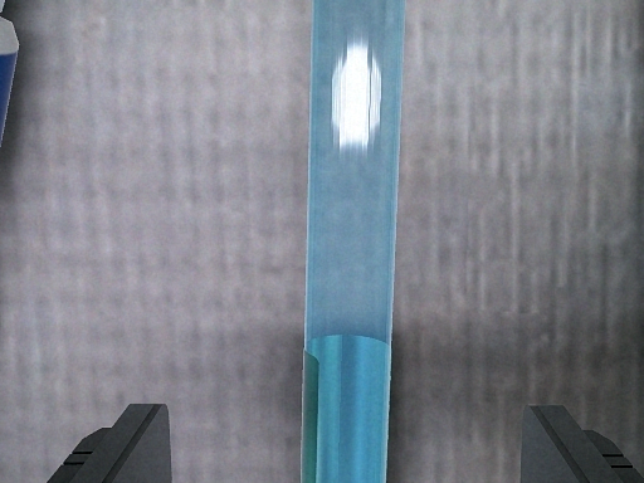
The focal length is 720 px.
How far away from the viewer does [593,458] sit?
0.12 m

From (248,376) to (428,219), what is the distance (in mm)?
76

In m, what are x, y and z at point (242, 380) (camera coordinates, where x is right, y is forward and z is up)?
(-0.026, 0.232, -0.045)

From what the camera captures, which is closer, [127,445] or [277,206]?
[127,445]

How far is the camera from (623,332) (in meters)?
0.23

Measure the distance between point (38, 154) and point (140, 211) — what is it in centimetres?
3.6

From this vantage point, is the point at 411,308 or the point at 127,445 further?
the point at 411,308

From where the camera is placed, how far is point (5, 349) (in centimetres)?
23.3

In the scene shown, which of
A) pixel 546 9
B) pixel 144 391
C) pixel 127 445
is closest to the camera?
pixel 127 445

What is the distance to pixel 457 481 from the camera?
234 millimetres

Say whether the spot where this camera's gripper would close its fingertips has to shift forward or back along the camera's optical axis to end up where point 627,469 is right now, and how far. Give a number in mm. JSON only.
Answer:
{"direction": "back", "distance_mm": 26}

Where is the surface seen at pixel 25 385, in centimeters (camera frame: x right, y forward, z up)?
(-9.6, 23.4, -4.7)

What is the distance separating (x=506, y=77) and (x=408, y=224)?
0.173 feet

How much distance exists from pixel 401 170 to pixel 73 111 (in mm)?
102

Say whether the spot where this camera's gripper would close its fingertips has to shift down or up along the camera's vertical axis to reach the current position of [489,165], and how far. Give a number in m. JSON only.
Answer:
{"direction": "up", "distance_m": 0.065}

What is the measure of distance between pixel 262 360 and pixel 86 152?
8.5 cm

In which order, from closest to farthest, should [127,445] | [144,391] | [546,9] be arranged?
[127,445] < [546,9] < [144,391]

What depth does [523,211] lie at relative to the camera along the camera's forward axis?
0.22m

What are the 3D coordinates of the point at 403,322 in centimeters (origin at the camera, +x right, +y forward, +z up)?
(2.6, 22.7, -2.6)

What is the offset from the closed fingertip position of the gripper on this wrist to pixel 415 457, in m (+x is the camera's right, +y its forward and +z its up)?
(0.026, 0.085, -0.028)

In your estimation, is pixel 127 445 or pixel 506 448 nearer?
pixel 127 445

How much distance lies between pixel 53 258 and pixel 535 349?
15.4 cm

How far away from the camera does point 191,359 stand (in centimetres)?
23.1

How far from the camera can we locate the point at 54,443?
0.777ft

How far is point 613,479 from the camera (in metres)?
0.11

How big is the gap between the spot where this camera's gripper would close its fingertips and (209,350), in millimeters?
92

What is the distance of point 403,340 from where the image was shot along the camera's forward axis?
22.8 cm
